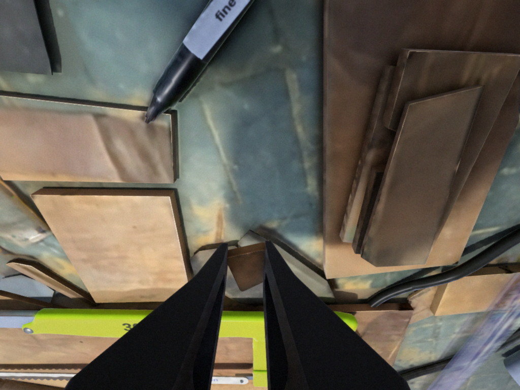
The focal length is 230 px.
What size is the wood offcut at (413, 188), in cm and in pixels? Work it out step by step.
Real size ≈ 9.3 cm
Endpoints: (387, 266), (446, 92)
Size in the image = √((446 − 387)² + (266 − 92)²) = 184 px
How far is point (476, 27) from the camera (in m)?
0.094
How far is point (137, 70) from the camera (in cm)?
10.8
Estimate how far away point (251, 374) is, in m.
0.216
